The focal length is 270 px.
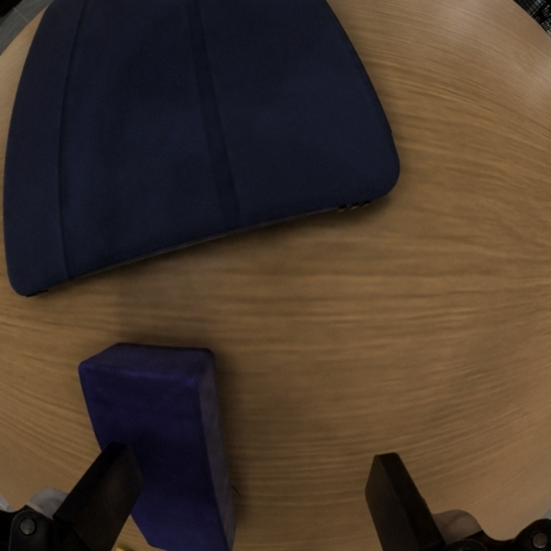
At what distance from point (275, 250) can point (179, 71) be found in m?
0.087

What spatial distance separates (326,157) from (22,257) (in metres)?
0.144

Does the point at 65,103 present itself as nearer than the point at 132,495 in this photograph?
No

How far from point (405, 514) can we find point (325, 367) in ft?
0.226

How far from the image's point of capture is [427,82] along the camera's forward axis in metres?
0.096

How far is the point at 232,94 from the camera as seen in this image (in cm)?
8.4

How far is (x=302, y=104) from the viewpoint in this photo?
84 mm

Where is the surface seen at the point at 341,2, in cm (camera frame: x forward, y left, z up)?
(9.2, -3.8, 15.9)

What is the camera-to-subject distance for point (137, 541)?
11.5 cm

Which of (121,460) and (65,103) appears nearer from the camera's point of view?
(121,460)

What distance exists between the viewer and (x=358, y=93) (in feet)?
0.272

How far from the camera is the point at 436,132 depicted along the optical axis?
0.098 meters

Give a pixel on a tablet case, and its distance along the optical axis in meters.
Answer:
(259, 103), 0.084 meters

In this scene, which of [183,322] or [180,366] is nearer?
[180,366]

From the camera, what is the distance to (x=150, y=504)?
78mm

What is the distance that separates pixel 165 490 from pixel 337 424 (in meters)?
0.081

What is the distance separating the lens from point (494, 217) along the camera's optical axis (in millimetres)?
100

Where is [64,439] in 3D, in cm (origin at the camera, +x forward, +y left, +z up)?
(10.8, 13.5, -10.5)
